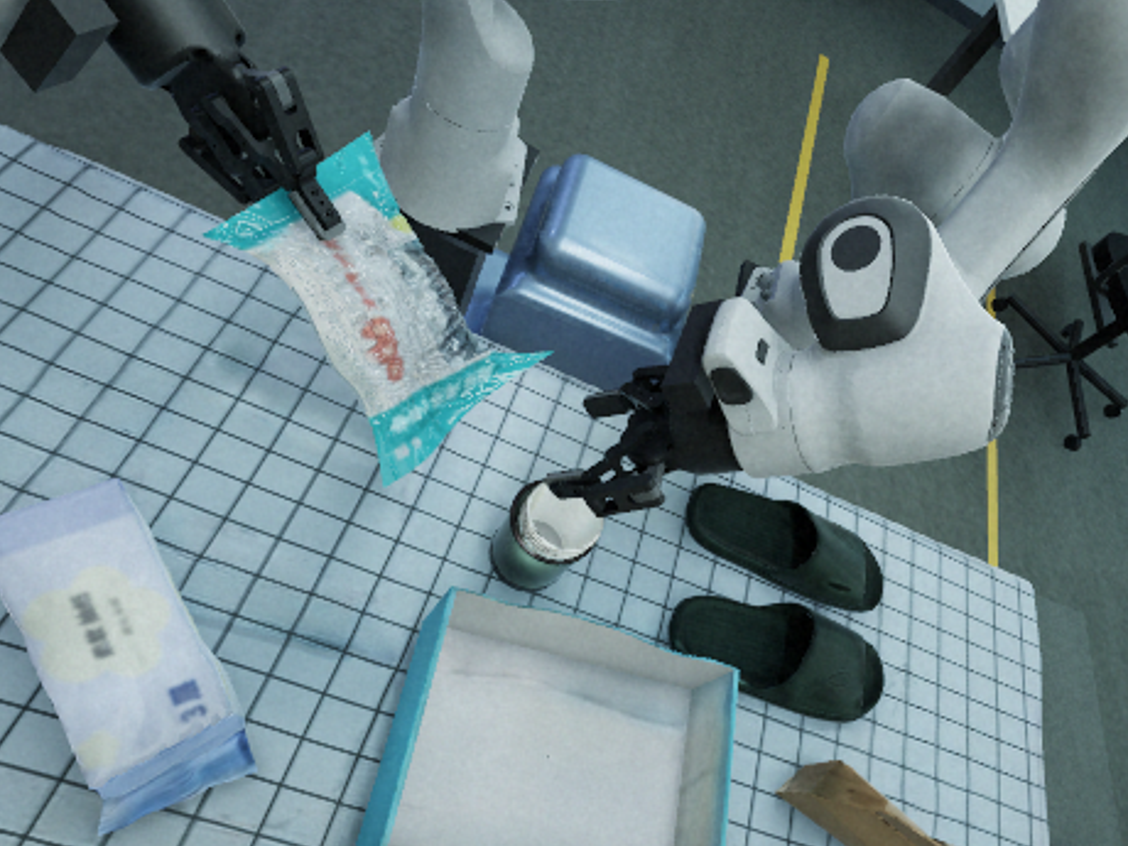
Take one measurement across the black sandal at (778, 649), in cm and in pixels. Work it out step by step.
Real span ≈ 11.3 cm
Edges: (759, 701), (795, 603)
Span in pixels = √((795 − 759)² + (701 − 603)²) = 104 px
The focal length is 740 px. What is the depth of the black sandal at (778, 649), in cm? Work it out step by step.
Depth = focal length × real span ÷ span in pixels = 740 × 11.3 ÷ 104 = 80.4 cm
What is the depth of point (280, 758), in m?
0.601
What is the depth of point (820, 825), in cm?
76.5
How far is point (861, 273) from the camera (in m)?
0.469
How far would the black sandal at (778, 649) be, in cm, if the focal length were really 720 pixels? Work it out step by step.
Depth = focal length × real span ÷ span in pixels = 720 × 11.3 ÷ 104 = 78.2 cm
